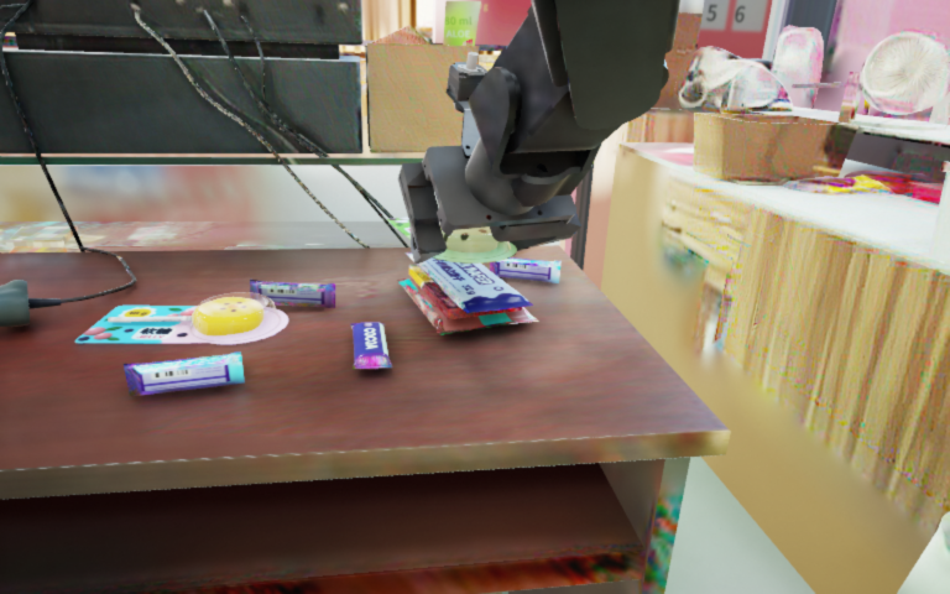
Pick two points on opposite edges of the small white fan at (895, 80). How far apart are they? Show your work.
Physical size ≈ 22.2 cm
Endpoints: (893, 128), (898, 31)
Size in pixels = √((898 − 893)² + (128 − 31)²) = 97 px
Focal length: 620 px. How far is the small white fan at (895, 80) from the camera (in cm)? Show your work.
Distance from the camera = focal length × physical size ÷ size in pixels = 620 × 22.2 ÷ 97 = 141.9 cm
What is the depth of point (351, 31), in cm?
69.1
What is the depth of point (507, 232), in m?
0.442
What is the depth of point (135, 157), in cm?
65.6
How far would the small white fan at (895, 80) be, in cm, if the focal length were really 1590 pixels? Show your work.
Distance from the camera = focal length × physical size ÷ size in pixels = 1590 × 22.2 ÷ 97 = 363.9 cm
